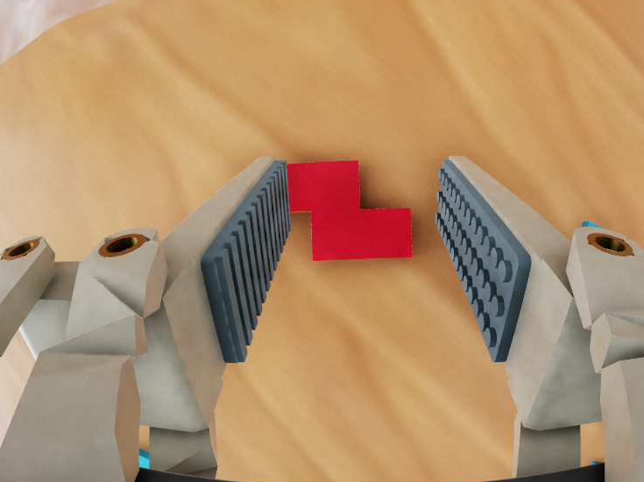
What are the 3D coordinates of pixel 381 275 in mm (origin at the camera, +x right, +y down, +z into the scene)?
(18, 10, 121)

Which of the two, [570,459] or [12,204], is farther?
[12,204]

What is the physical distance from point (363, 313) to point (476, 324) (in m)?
0.037

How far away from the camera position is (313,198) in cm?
11.9

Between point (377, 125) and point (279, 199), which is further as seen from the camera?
point (377, 125)

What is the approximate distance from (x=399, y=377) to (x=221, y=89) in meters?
0.113

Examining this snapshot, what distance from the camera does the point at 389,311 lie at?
0.121 m

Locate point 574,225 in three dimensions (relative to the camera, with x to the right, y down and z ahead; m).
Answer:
(0.085, -0.007, 0.116)

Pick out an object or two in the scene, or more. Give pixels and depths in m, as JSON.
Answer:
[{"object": "red zigzag block", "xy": [337, 232], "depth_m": 0.118}]

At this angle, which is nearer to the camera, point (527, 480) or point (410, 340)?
point (527, 480)

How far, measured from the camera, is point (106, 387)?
22mm

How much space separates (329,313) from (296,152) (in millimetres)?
52

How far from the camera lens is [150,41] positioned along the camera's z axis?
13.1 cm

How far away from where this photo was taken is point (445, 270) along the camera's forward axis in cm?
12.0

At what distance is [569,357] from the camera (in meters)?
0.039

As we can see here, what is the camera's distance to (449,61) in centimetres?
12.1

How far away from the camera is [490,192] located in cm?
6.9

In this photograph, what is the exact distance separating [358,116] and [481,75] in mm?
45
